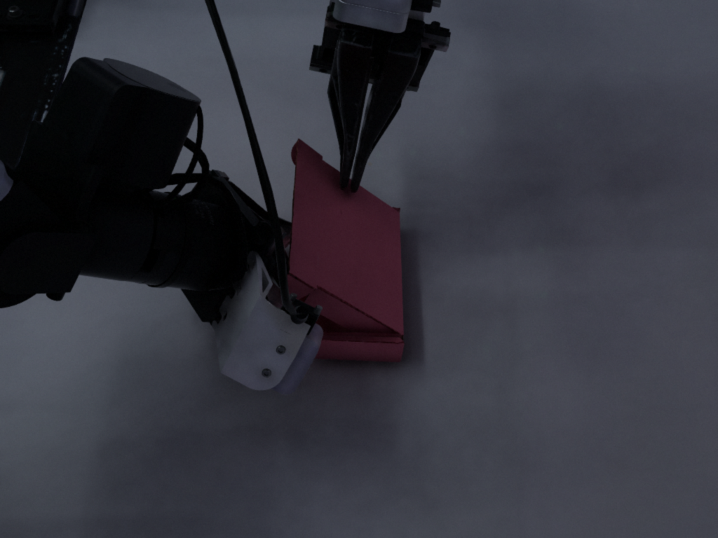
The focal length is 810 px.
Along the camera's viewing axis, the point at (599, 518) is 50.6 cm out.
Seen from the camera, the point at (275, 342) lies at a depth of 46.7 cm.
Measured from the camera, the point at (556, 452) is 53.3 cm away.
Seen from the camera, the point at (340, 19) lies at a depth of 45.3 cm.
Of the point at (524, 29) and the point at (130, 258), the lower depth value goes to the point at (130, 258).
